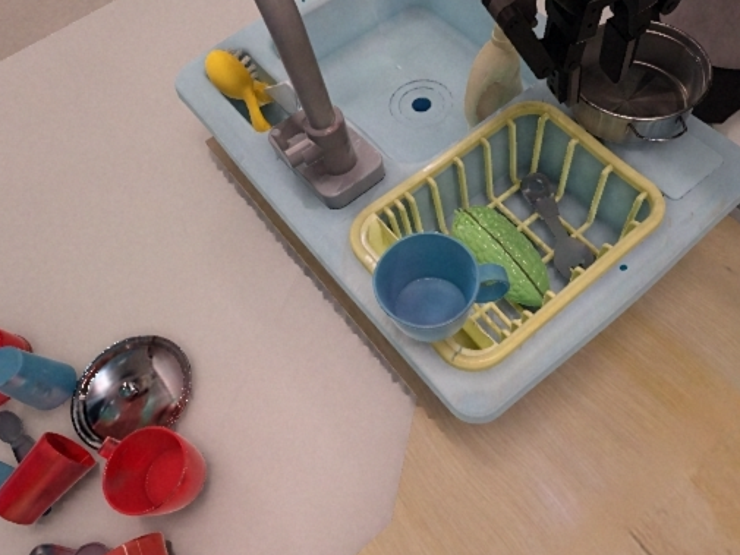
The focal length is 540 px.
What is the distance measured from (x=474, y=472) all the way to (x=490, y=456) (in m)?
0.016

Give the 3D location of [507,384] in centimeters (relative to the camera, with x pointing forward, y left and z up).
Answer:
(30.8, -8.1, -6.3)

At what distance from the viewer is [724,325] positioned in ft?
1.240

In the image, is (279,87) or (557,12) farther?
(279,87)

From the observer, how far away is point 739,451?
0.337 m

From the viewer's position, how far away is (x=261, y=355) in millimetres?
461

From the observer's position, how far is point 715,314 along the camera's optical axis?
1.258ft

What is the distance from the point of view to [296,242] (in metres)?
0.493

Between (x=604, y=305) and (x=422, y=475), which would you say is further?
(x=422, y=475)

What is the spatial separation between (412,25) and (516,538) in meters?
0.480

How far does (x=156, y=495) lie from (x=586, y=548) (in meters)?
0.310

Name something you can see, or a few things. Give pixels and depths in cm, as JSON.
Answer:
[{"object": "yellow-green dish rack", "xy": [368, 235], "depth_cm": 37.3}, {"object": "gray faucet", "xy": [314, 129], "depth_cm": 35.1}, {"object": "green bitter melon", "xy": [520, 254], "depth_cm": 36.4}, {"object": "blue cup", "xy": [443, 300], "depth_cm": 33.1}, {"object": "red cup", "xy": [158, 482], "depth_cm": 42.5}]

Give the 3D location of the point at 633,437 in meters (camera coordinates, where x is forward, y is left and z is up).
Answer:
(0.356, -0.185, -0.112)

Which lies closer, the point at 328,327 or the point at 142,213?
the point at 328,327

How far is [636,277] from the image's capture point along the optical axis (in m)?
0.322

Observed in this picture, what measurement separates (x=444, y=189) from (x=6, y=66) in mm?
587

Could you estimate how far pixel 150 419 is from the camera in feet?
1.482

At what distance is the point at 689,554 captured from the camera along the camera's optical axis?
12.46 inches
